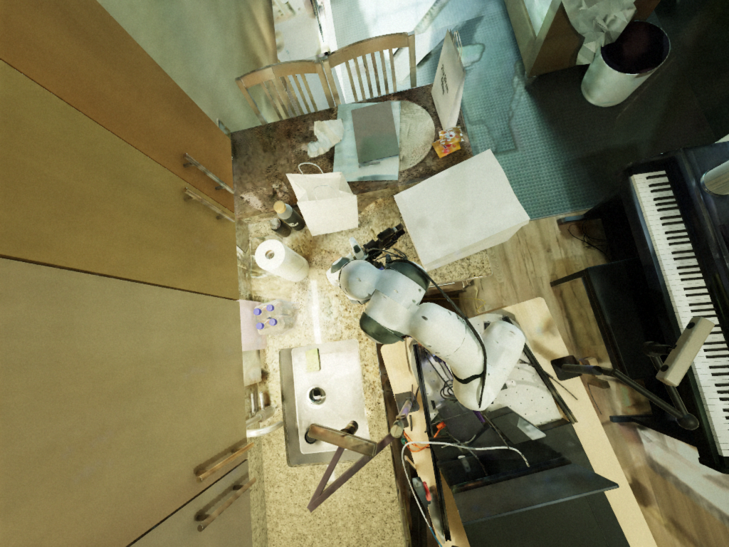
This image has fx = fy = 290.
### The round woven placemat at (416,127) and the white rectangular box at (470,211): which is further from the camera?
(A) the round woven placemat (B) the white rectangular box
A

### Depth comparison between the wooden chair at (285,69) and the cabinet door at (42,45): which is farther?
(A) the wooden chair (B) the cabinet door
A

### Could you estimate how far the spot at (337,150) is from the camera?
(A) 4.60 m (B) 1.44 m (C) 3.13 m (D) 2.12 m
B

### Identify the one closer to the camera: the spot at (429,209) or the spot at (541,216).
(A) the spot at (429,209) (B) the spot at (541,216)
A

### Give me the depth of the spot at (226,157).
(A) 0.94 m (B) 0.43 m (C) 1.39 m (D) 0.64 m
A

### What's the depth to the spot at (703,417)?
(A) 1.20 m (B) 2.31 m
A

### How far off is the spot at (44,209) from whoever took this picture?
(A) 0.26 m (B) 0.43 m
B

